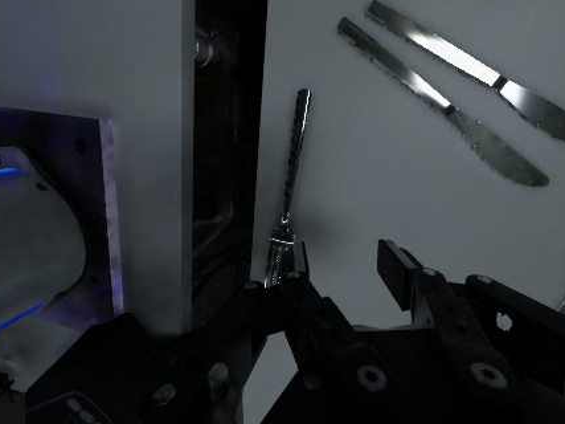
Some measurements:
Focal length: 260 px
> Along the approach axis, how far is the silver knife near (504, 159) ahead of the jaws?
About 7.0 cm.
> Teleop check — nudging the hand 5 cm forward, would it still be short of the silver fork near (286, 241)? Answer yes or no.
Yes.
> what's the in-plane offset to the silver knife near (504, 159) from the tool tip's line
Right by 14.7 cm, then up by 5.2 cm.
> What is the Euclidean distance from the gripper fingertips to the spot at pixel (37, 170)?
About 29.7 cm.
